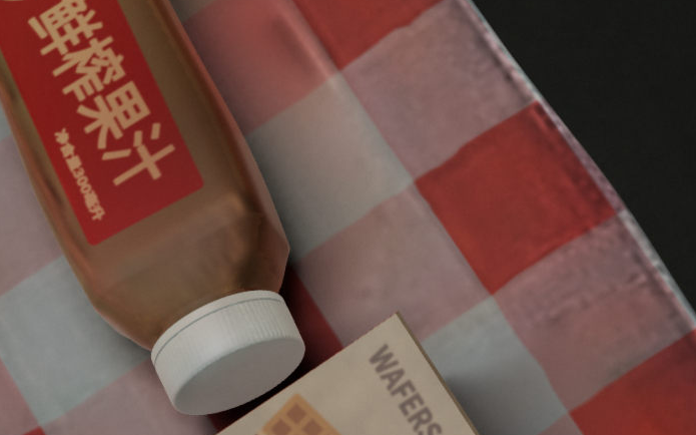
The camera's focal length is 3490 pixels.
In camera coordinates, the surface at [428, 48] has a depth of ninety-six centimetres.
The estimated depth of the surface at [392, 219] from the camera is ninety-five centimetres.
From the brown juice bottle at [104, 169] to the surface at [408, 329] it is ten centimetres.
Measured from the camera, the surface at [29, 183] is ninety-eight centimetres away.
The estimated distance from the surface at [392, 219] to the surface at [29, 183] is eleven centimetres.
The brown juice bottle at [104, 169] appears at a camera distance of ninety-three centimetres.
